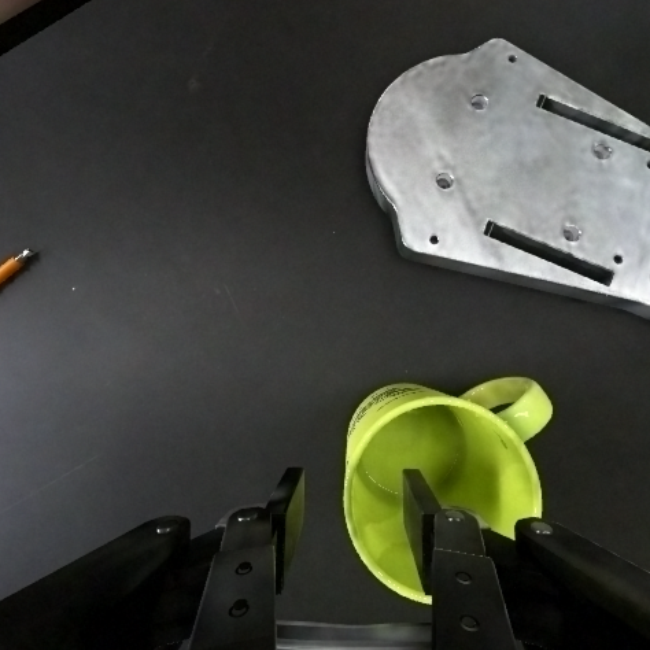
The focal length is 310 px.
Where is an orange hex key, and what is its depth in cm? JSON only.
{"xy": [8, 270], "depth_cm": 23.8}
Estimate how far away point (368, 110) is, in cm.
26.2
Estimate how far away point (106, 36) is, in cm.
26.9
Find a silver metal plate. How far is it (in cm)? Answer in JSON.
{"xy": [594, 188], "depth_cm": 23.4}
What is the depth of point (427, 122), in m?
0.239
